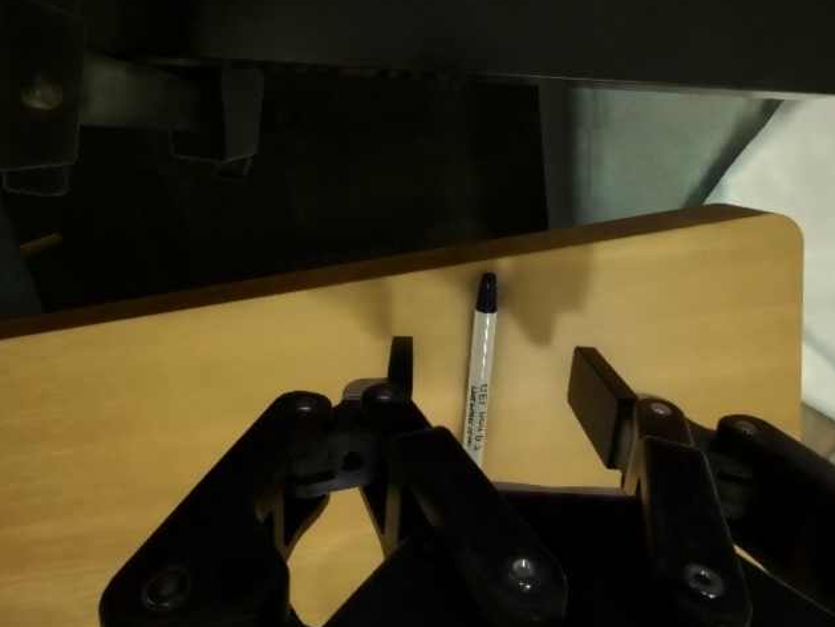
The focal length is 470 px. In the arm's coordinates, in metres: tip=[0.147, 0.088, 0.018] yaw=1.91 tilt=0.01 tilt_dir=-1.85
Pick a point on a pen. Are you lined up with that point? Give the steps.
Pen: at (482, 328)
Spot straight below the gripper: (484, 348)
Offset right in the picture ≈ -0.001 m
Offset up in the picture ≈ 0.008 m
Picture right, in the arm's axes = (cos(yaw), sin(yaw)) = (cos(1.91), sin(1.91)) = (-0.333, 0.943)
Picture up, in the arm's axes = (-sin(yaw), cos(yaw)) = (-0.943, -0.333)
Move = offset right × picture right + offset up × picture up = -0.001 × (-0.333, 0.943) + 0.008 × (-0.943, -0.333) = (-0.007, -0.004) m
New position = tip + move = (0.147, 0.088) + (-0.007, -0.004) = (0.140, 0.084) m
Distance to move = √((-0.007)² + (-0.004)²) = 0.008 m
Lined up (within 0.02 m)? 0.008 < 0.02, so yes
